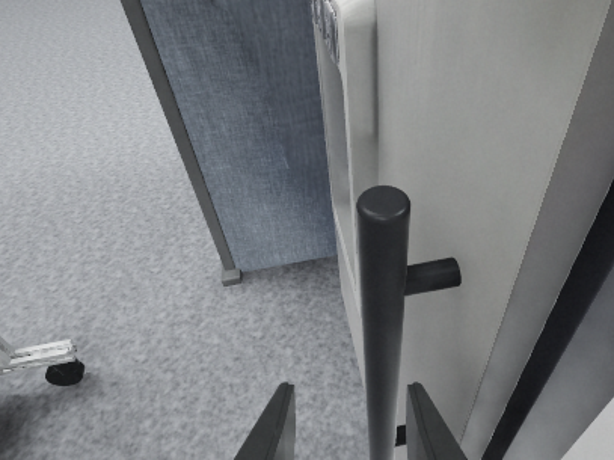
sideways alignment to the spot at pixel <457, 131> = Right 2.4 centimeters.
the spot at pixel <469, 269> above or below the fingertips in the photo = Above.
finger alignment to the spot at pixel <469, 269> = Right 2.9 centimeters / up 2.3 centimeters.
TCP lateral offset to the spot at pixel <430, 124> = Right 2.1 centimeters.
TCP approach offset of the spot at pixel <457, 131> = 2.0 centimeters.
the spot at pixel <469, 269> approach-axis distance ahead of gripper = 2.1 centimeters.
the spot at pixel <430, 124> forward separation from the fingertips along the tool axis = 3.8 centimeters.
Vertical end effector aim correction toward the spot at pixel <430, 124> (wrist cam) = Up.
